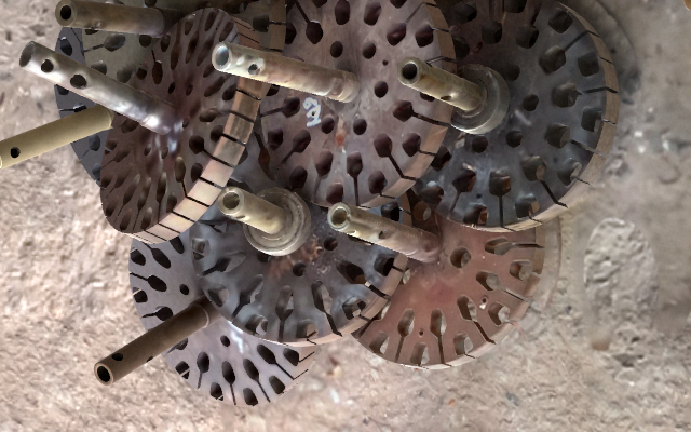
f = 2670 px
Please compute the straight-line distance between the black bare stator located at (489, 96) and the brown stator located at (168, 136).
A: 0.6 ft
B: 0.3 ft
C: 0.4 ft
A
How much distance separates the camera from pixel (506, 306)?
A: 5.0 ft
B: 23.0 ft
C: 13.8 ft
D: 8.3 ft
A
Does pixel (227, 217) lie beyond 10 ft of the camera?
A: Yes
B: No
B
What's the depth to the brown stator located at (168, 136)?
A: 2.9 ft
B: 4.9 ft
B
